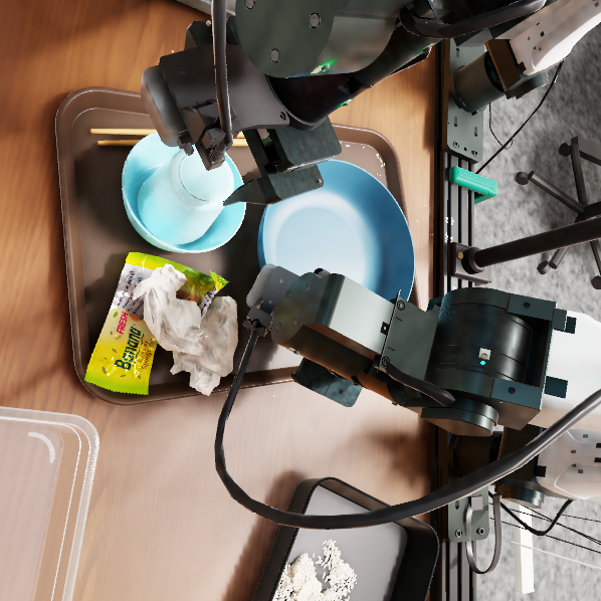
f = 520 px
[request] Not the pixel distance, the real one: how far is the crumpled white tissue at (x=161, y=299) from pixel (x=413, y=417) in centimetres? Roughly is fine. Use a full sentence.
[reply] Measured in 3D, the distance from the crumpled white tissue at (x=161, y=299) to pixel (x=413, y=417) is 35cm.
[request] Not the pixel distance, the real one: how far is pixel (x=247, y=574) from pixel (x=173, y=209) in centimetres? Roughly is fine. Use a full sentence.
[reply] Measured in 3D, the distance from pixel (x=247, y=574) to pixel (x=173, y=209) is 36cm.
[request] Not the pixel distance, the real one: how far is pixel (x=325, y=0) from pixel (x=403, y=241) in centimetres? Roughly is fine. Use a full sentence.
[reply] Measured in 3D, the distance from pixel (x=325, y=0) to pixel (x=403, y=241) is 42cm.
[request] Not the pixel distance, the real one: how far is pixel (x=507, y=553) from pixel (x=458, y=444) in centimetres? Roughly is fine. Use a full sentence.
[reply] Measured in 3D, the distance from pixel (x=507, y=553) to pixel (x=458, y=444) is 140cm.
[request] What's the distance to the crumpled white tissue at (x=161, y=299) from the camera position in centimetres? Roughly is fine. Use a full sentence.
[reply] The camera sees the crumpled white tissue at (x=161, y=299) at a depth of 47cm.
[request] Report the depth value at pixel (x=173, y=209). (Unit: centimetres) Roughly is fine. Use a full sentence.
[reply] The range from the camera to pixel (x=173, y=209) is 46cm.
[request] Estimate how far from the lens pixel (x=507, y=553) is. (Unit: centimetres) Roughly is fine. Use a full sentence.
[reply] In camera coordinates, pixel (x=507, y=553) has a depth of 174cm.
[request] Tell me whether pixel (x=403, y=241) is closer to the camera than pixel (x=247, y=574).
[reply] no
